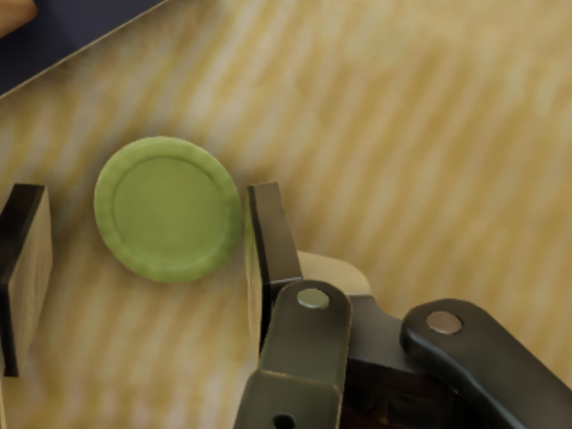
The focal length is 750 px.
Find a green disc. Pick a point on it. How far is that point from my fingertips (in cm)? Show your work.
Where the fingertips would meet: pixel (148, 215), depth ≈ 16.5 cm
Green disc: pixel (189, 235), depth ≈ 16.6 cm
Ahead = object depth - fingertip depth = 16.6 - 16.5 = 0.1 cm
Right of the fingertips ≈ 0.9 cm
Down from the fingertips ≈ 0.5 cm
Distance = √(ahead² + right² + down²) = √(0.1² + 0.9² + 0.5²) = 1.0 cm
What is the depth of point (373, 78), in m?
0.171
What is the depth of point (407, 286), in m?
0.172
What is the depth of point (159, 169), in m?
0.165
